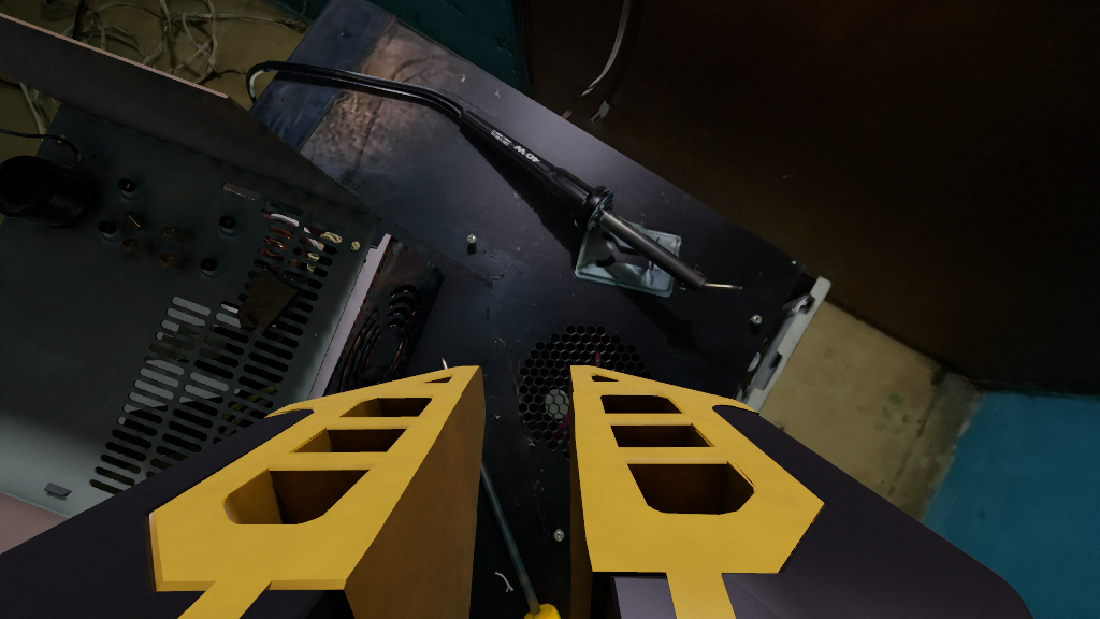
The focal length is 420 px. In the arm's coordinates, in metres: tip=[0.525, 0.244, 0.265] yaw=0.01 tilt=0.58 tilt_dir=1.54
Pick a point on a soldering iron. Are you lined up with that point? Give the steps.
Soldering iron: at (583, 201)
Where the gripper would land: (536, 355)
Gap right in the picture ~ 0.026 m
Gap up in the picture ~ 0.085 m
Picture right, in the arm's axes = (cos(yaw), sin(yaw)) = (cos(0.01), sin(0.01)) = (1.000, 0.010)
Picture up, in the arm's axes = (-sin(yaw), cos(yaw)) = (-0.010, 1.000)
Move = gap right * picture right + gap up * picture up = 0.026 * (1.000, 0.010) + 0.085 * (-0.010, 1.000) = (0.025, 0.085) m
Goal = tip + move = (0.525, 0.244) + (0.025, 0.085) = (0.550, 0.329) m
Distance to move = sqrt(0.025**2 + 0.085**2) = 0.089 m
Lined up (within 0.02 m)? 0.089 >= 0.02, so no
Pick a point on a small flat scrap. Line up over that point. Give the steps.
Small flat scrap: at (264, 305)
Where the gripper would land: (536, 355)
Gap right in the picture ~ -0.105 m
Gap up in the picture ~ 0.023 m
Picture right, in the arm's axes = (cos(yaw), sin(yaw)) = (cos(0.01), sin(0.01)) = (1.000, 0.010)
Picture up, in the arm's axes = (-sin(yaw), cos(yaw)) = (-0.010, 1.000)
Move = gap right * picture right + gap up * picture up = -0.105 * (1.000, 0.010) + 0.023 * (-0.010, 1.000) = (-0.105, 0.022) m
Goal = tip + move = (0.525, 0.244) + (-0.105, 0.022) = (0.420, 0.266) m
Distance to move = sqrt((-0.105)**2 + 0.022**2) = 0.107 m
Already lined up (within 0.02 m)? 0.107 >= 0.02, so no
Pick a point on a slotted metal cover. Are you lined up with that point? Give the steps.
Slotted metal cover: at (189, 140)
Where the gripper would land: (536, 355)
Gap right in the picture ~ -0.123 m
Gap up in the picture ~ 0.081 m
Picture right, in the arm's axes = (cos(yaw), sin(yaw)) = (cos(0.01), sin(0.01)) = (1.000, 0.010)
Picture up, in the arm's axes = (-sin(yaw), cos(yaw)) = (-0.010, 1.000)
Move = gap right * picture right + gap up * picture up = -0.123 * (1.000, 0.010) + 0.081 * (-0.010, 1.000) = (-0.124, 0.080) m
Goal = tip + move = (0.525, 0.244) + (-0.124, 0.080) = (0.401, 0.324) m
Distance to move = sqrt((-0.124)**2 + 0.080**2) = 0.148 m
Lined up (within 0.02 m)? 0.148 >= 0.02, so no
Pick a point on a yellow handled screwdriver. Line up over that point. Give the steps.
Yellow handled screwdriver: at (547, 613)
Where the gripper would land: (536, 355)
Gap right in the picture ~ 0.007 m
Gap up in the picture ~ -0.136 m
Picture right, in the arm's axes = (cos(yaw), sin(yaw)) = (cos(0.01), sin(0.01)) = (1.000, 0.010)
Picture up, in the arm's axes = (-sin(yaw), cos(yaw)) = (-0.010, 1.000)
Move = gap right * picture right + gap up * picture up = 0.007 * (1.000, 0.010) + (-0.136) * (-0.010, 1.000) = (0.008, -0.136) m
Goal = tip + move = (0.525, 0.244) + (0.008, -0.136) = (0.533, 0.108) m
Distance to move = sqrt(0.008**2 + (-0.136)**2) = 0.136 m
Already lined up (within 0.02 m)? 0.136 >= 0.02, so no
